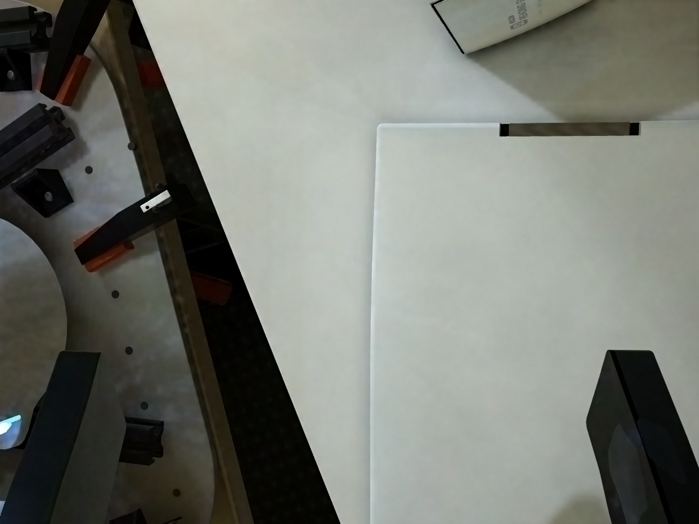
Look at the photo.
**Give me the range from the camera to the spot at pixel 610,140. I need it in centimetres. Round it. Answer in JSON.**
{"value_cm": 25}

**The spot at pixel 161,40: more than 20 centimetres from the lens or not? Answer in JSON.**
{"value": true}

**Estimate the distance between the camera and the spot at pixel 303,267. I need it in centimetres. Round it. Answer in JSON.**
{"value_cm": 32}

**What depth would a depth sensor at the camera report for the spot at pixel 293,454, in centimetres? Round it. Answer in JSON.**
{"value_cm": 133}

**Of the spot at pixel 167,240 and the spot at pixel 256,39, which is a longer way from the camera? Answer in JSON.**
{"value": "spot at pixel 167,240"}

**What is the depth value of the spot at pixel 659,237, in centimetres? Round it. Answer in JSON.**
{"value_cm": 25}

